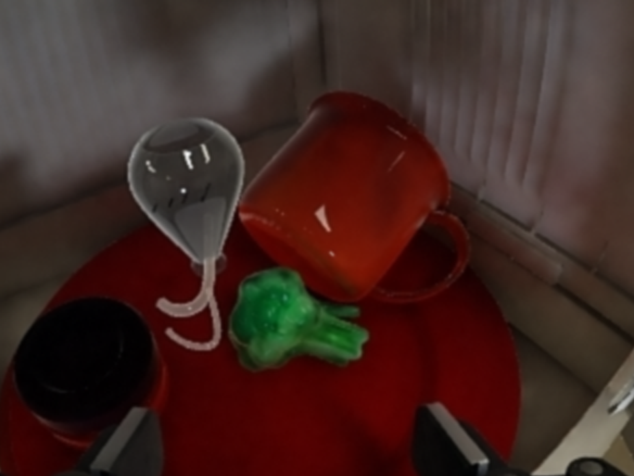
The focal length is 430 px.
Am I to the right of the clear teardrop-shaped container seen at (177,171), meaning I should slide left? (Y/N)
Y

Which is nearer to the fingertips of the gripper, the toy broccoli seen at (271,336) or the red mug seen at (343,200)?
toy broccoli

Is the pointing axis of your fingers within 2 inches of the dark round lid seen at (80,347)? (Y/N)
N

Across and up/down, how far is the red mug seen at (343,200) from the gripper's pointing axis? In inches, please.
right by 1, then up by 3

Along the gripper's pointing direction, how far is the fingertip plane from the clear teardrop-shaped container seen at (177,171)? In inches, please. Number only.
3

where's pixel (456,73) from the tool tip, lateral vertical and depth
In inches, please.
right by 3, then up by 5, then forward by 3

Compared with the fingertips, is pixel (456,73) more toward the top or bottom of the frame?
top

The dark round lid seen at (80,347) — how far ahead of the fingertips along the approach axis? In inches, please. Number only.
2

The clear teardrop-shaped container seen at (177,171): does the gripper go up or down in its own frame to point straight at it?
up

